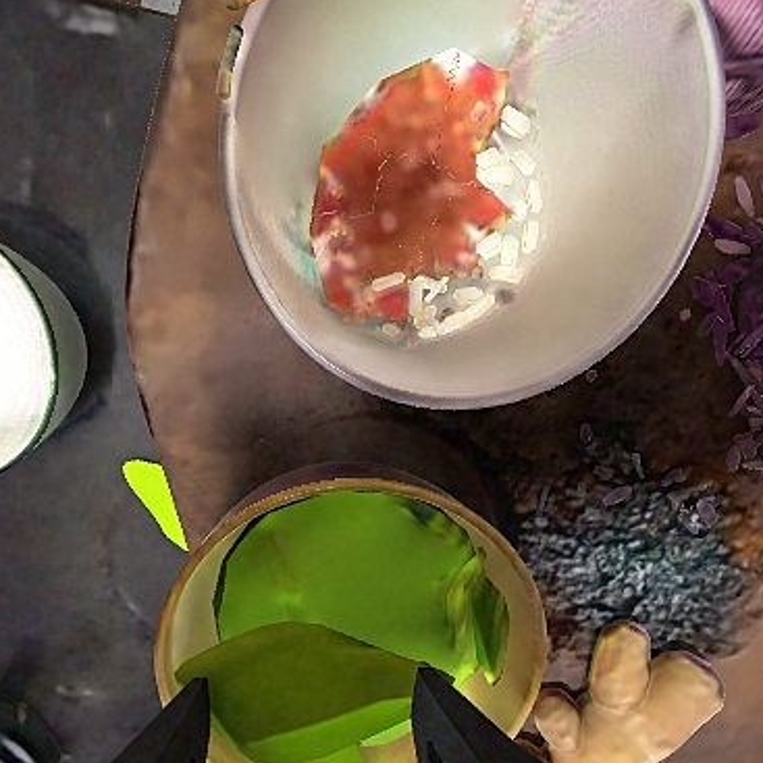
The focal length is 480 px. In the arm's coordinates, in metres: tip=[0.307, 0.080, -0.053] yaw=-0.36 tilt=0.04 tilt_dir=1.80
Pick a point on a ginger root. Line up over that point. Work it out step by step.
Ginger root: at (622, 712)
Where the gripper would land: (312, 584)
Error right in the image ≈ 0.126 m
Error up in the image ≈ -0.073 m
Image right, in the arm's axes = (cos(yaw), sin(yaw)) = (cos(-0.36), sin(-0.36)) = (0.936, -0.352)
Image up, in the arm's axes = (-sin(yaw), cos(yaw)) = (0.352, 0.936)
Move = error right × image right + error up × image up = 0.126 × (0.936, -0.352) + (-0.073) × (0.352, 0.936) = (0.092, -0.113) m
Goal = tip + move = (0.307, 0.080) + (0.092, -0.113) = (0.399, -0.033) m
Length of the move = √(0.092² + (-0.113)²) = 0.146 m
Lined up to begin with (within 0.02 m)? 0.146 ≥ 0.02, so no
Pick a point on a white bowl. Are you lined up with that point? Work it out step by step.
White bowl: at (597, 36)
Where the gripper would land: (312, 584)
Error right in the image ≈ 0.068 m
Error up in the image ≈ 0.148 m
Image right, in the arm's axes = (cos(yaw), sin(yaw)) = (cos(-0.36), sin(-0.36)) = (0.936, -0.352)
Image up, in the arm's axes = (-sin(yaw), cos(yaw)) = (0.352, 0.936)
Move = error right × image right + error up × image up = 0.068 × (0.936, -0.352) + 0.148 × (0.352, 0.936) = (0.116, 0.115) m
Goal = tip + move = (0.307, 0.080) + (0.116, 0.115) = (0.423, 0.195) m
Length of the move = √(0.116² + 0.115²) = 0.163 m
Lined up (within 0.02 m)? 0.163 ≥ 0.02, so no
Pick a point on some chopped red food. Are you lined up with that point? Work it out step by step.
Chopped red food: at (416, 190)
Where the gripper would land: (312, 584)
Error right in the image ≈ 0.030 m
Error up in the image ≈ 0.117 m
Image right, in the arm's axes = (cos(yaw), sin(yaw)) = (cos(-0.36), sin(-0.36)) = (0.936, -0.352)
Image up, in the arm's axes = (-sin(yaw), cos(yaw)) = (0.352, 0.936)
Move = error right × image right + error up × image up = 0.030 × (0.936, -0.352) + 0.117 × (0.352, 0.936) = (0.069, 0.099) m
Goal = tip + move = (0.307, 0.080) + (0.069, 0.099) = (0.376, 0.179) m
Length of the move = √(0.069² + 0.099²) = 0.121 m
Lined up (within 0.02 m)? 0.121 ≥ 0.02, so no
